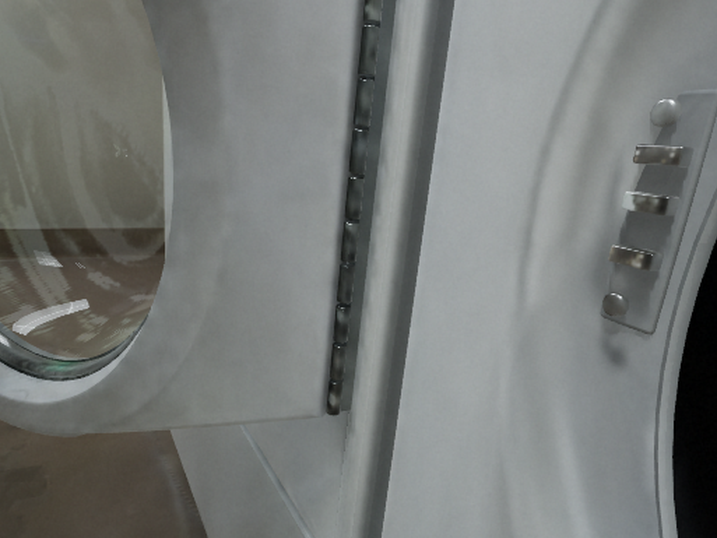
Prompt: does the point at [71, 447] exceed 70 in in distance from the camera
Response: Nope.

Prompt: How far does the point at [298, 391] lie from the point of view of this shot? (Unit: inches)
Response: It's about 11.4 in away.

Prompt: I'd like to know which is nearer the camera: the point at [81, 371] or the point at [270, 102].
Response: It's the point at [270, 102].

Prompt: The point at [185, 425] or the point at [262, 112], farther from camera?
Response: It would be the point at [185, 425].

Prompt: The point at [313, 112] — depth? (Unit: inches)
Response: 10.0 in from the camera.

